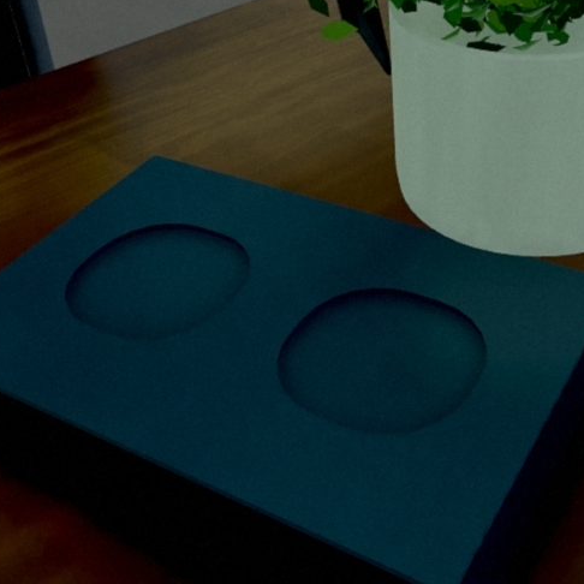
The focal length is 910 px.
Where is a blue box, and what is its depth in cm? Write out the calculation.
Position in the image: (214, 319)
Opposite edges: (207, 569), (309, 197)
Size in pixels = √((309 − 207)² + (569 − 197)²) = 386 px
True size ≈ 16.2 cm
Distance from the camera = focal length × true size / size in pixels = 910 × 16.2 / 386 = 38.2 cm
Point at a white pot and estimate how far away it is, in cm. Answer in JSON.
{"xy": [532, 10], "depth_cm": 26.7}
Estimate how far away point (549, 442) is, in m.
0.32
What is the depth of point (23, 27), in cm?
78.6
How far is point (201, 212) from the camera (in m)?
0.41
